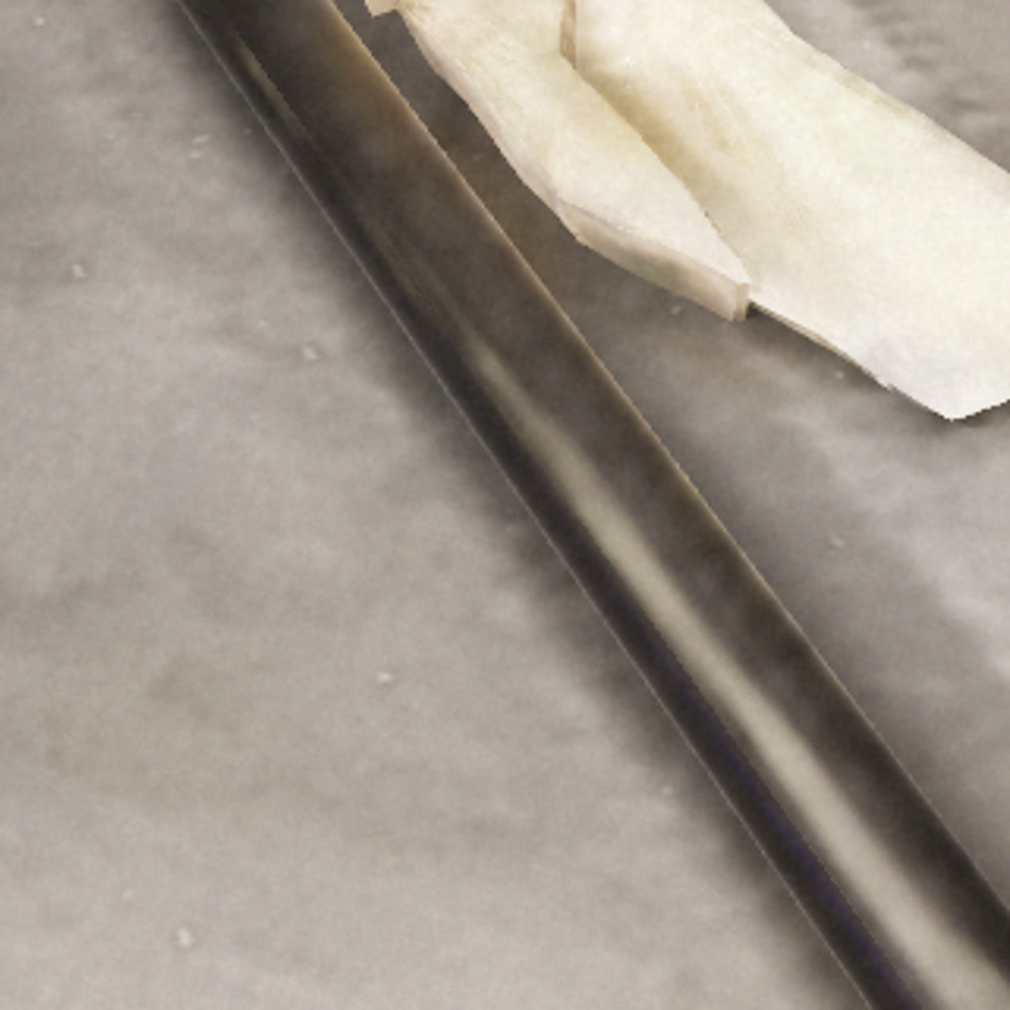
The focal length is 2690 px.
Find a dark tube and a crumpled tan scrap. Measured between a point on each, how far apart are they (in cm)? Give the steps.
Dark tube: at (869, 854), depth ≈ 33.1 cm
Crumpled tan scrap: at (756, 117), depth ≈ 42.5 cm
Offset across the image ≈ 11.4 cm
Depth offset = 42.5 - 33.1 = 9.4 cm
Total distance = √(offset across the image² + depth offset²) = √(11.4² + 9.4²) = 14.8 cm
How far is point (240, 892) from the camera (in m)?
0.37
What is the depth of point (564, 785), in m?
0.37
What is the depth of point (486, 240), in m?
0.41
